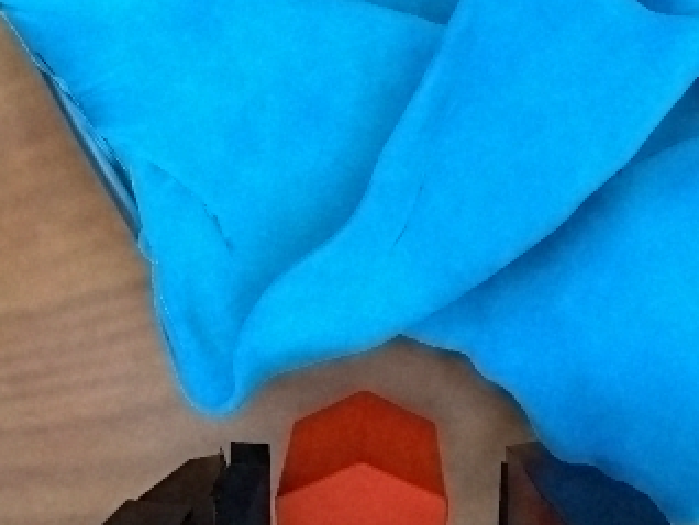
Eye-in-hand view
19 cm — is pixel column 456, row 367 closer than that to the camera? Return a boolean. Answer: true
20 cm — is pixel column 691, row 157 closer than that to the camera? Return a boolean. Answer: true
11 cm — is pixel column 583, row 150 closer than that to the camera? Return a boolean. Answer: true
